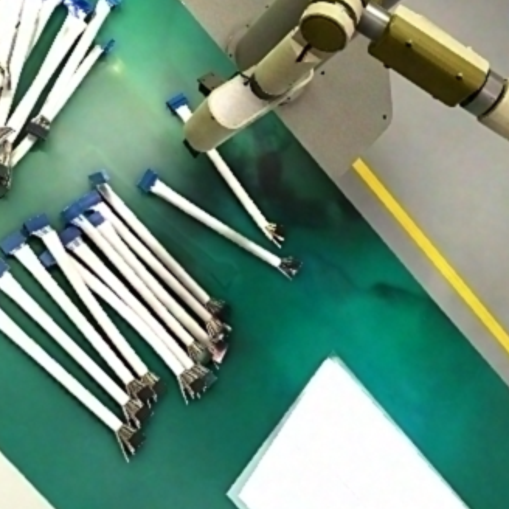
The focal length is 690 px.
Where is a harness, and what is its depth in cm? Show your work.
Pixel: (56, 247)
Opposite edges: (33, 218), (158, 396)
Apparent span = sqrt((158 - 33)**2 + (396 - 218)**2) = 218 px
Physical span ~ 24.9 cm
Depth = focal length * physical span / apparent span = 690 * 24.9 / 218 = 78.8 cm
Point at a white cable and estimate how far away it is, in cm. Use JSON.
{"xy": [245, 202], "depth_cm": 91.8}
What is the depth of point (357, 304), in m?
0.97
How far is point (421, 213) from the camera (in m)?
2.05
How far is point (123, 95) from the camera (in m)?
0.89
